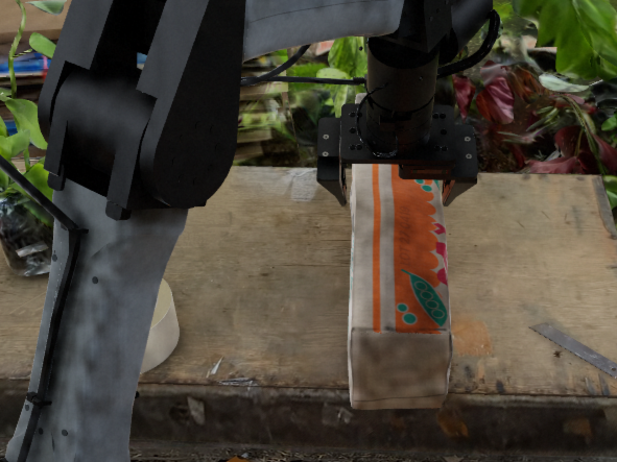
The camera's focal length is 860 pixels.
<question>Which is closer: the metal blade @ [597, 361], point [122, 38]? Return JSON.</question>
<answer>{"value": "point [122, 38]"}</answer>
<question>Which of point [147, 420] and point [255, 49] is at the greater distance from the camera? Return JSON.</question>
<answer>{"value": "point [147, 420]"}</answer>
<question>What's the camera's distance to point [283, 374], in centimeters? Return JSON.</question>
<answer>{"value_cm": 80.7}</answer>
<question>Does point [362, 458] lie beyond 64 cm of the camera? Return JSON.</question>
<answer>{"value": true}</answer>
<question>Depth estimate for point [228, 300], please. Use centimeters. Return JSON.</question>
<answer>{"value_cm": 89.5}</answer>
